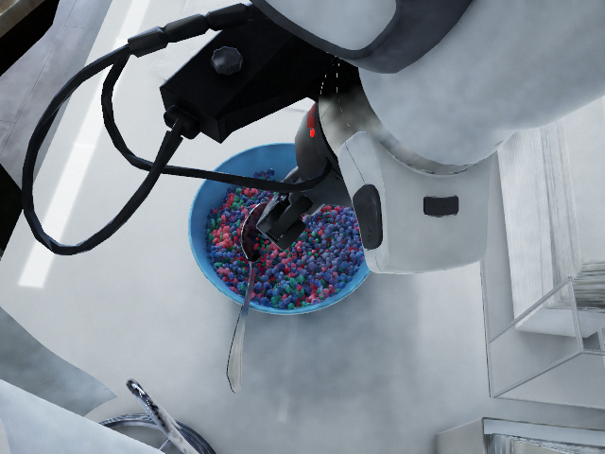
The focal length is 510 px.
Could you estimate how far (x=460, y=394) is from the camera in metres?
0.455

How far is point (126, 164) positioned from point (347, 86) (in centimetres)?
38.6

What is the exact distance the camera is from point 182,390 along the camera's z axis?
44.8cm

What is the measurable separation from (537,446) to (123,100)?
540mm

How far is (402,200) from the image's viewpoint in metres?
0.241

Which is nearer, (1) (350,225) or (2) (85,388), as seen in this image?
(2) (85,388)

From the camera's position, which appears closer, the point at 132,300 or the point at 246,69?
the point at 246,69

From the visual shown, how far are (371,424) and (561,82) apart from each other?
349mm

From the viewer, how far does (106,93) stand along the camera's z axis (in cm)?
26.7

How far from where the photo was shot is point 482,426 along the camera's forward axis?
337mm

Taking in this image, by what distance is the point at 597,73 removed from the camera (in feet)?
0.533

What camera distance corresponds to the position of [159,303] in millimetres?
485

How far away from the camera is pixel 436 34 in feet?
0.562

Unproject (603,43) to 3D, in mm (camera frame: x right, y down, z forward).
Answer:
(89, -54, 152)

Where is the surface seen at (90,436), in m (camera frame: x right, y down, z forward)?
(-0.085, 0.084, 0.204)

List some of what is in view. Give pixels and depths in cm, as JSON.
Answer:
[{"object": "wire stand", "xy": [189, 437], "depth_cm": 41.2}, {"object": "blue bowl", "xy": [209, 188], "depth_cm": 48.4}, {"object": "metal spoon", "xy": [233, 371], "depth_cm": 36.7}]

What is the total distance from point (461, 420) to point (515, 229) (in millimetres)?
191

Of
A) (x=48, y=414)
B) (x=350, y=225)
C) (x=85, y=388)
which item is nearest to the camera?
(x=48, y=414)
